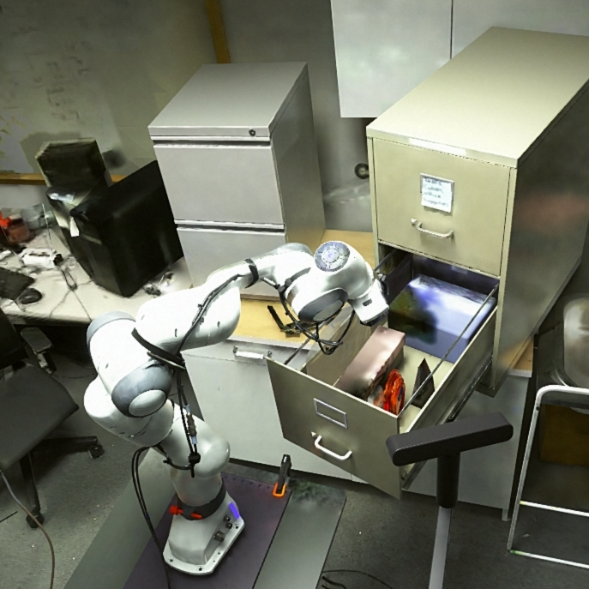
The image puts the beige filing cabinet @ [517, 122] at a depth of 152 cm.
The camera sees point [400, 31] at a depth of 210 cm.
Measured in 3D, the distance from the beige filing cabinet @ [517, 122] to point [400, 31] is 75 cm.
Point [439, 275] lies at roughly 195 cm from the camera.
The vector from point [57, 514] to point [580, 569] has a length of 211 cm.
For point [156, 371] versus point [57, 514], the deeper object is point [57, 514].
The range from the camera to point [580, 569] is 236 cm.
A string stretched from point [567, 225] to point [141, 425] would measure 138 cm.
